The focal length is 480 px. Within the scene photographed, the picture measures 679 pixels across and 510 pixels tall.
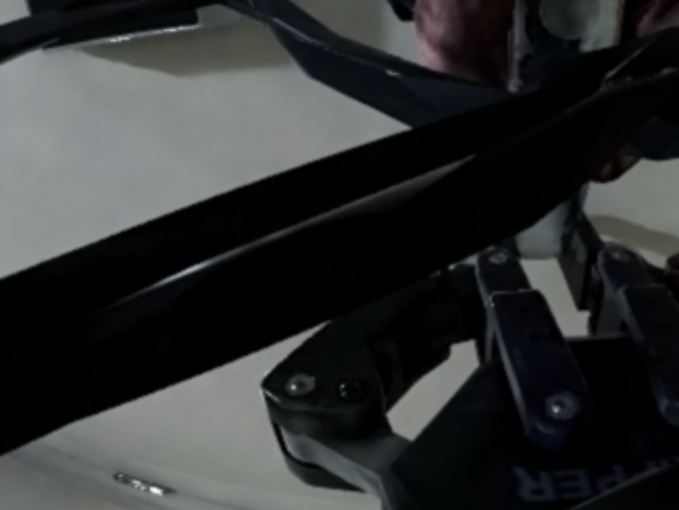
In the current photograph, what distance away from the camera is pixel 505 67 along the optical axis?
104mm

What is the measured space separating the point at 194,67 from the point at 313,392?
155 mm

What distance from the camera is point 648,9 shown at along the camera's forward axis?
8.2 centimetres

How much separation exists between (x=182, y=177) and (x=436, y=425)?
0.194m

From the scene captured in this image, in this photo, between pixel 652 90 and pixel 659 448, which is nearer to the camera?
pixel 652 90

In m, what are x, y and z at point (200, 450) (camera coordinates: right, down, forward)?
(-0.185, 0.252, 0.570)

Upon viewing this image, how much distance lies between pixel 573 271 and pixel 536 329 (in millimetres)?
63

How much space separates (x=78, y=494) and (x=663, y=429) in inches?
47.96

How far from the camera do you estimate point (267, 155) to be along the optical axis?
0.213 m

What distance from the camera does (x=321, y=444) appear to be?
0.085 metres

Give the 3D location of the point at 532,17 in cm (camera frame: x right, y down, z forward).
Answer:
(4.2, -5.2, 9.0)

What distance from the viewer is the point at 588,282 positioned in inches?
4.95

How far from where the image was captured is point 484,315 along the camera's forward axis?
0.121m

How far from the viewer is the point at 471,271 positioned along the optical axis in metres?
0.127

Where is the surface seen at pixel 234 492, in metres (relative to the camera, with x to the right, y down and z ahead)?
(-0.185, 0.390, 0.716)

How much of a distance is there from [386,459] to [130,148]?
0.678 ft

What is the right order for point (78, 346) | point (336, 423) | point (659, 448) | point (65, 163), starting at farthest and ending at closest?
point (65, 163), point (336, 423), point (659, 448), point (78, 346)

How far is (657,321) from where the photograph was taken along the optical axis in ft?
0.265

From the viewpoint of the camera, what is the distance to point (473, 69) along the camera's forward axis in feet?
0.338

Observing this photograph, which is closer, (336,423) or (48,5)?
(336,423)

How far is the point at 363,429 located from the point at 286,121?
0.147 metres

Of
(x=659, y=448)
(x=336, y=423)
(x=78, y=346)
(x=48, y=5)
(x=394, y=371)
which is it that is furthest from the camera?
(x=48, y=5)
